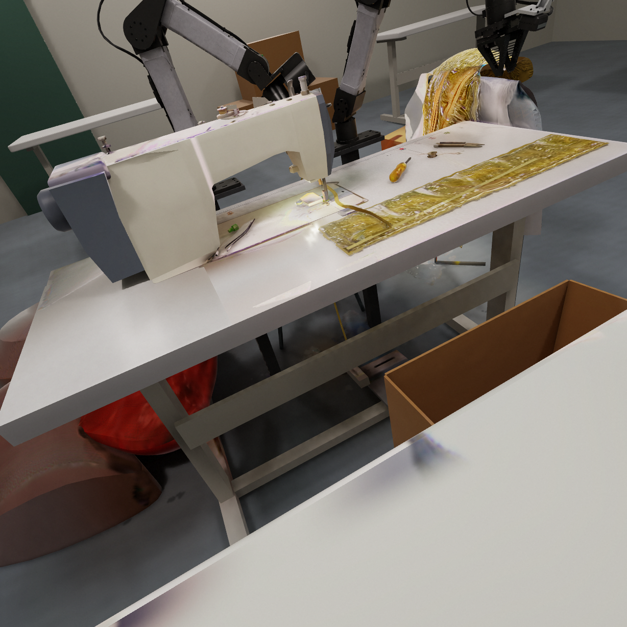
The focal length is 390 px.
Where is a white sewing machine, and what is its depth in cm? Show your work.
Location: (133, 192)
Edge pixels: (72, 230), (333, 136)
Size in the image = √((333 − 72)² + (230 − 136)²) = 277 px
True size ≈ 51.2 cm
Depth = focal length × true size / size in the image = 390 × 51.2 / 277 = 72.1 cm
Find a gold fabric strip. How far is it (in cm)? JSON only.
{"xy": [397, 224], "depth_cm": 70.3}
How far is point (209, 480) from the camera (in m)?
1.033
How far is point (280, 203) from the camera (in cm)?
93.1
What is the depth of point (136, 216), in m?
0.688
